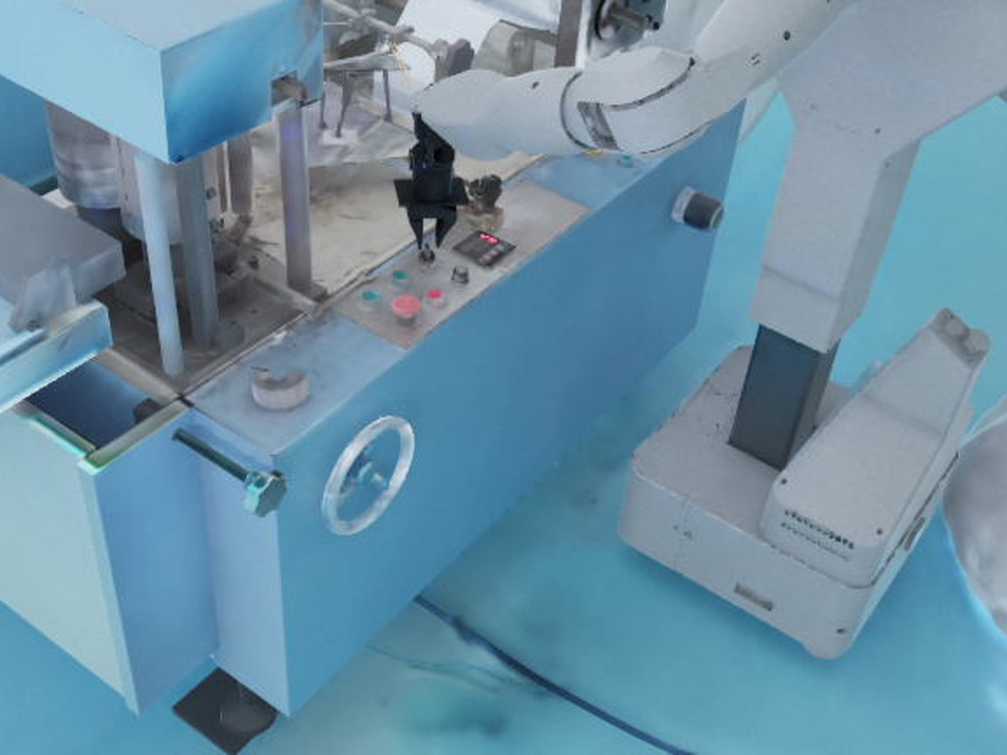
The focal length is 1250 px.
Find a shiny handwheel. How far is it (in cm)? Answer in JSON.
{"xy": [357, 462], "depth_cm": 173.8}
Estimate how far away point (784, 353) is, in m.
2.216
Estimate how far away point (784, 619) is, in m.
2.285
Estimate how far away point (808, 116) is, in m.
1.915
